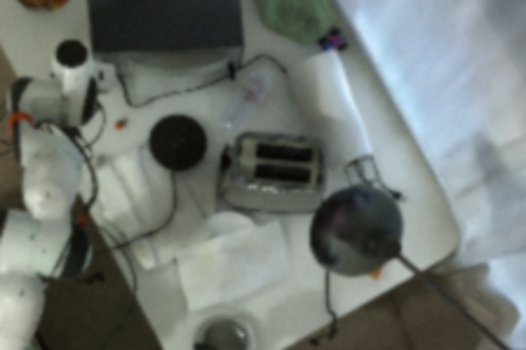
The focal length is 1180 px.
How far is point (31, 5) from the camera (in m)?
2.85
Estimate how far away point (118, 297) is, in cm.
357.7
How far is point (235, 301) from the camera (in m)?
2.88
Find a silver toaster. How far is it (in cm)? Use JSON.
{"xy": [247, 177], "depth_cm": 274.9}
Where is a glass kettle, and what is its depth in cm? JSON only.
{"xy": [233, 348], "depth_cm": 283.2}
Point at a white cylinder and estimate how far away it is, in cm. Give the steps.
Location: (325, 99)
Opposite edges: (310, 59), (353, 166)
Apparent size = √((353 − 310)² + (166 − 59)²) = 115 px
Physical size ≈ 28.7 cm
Depth = focal length × physical size / apparent size = 1180 × 28.7 / 115 = 294.5 cm
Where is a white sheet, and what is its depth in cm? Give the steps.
Location: (257, 259)
Opposite edges: (180, 279), (285, 252)
Apparent size = √((285 − 180)² + (279 − 252)²) = 108 px
Physical size ≈ 26.5 cm
Depth = focal length × physical size / apparent size = 1180 × 26.5 / 108 = 289.5 cm
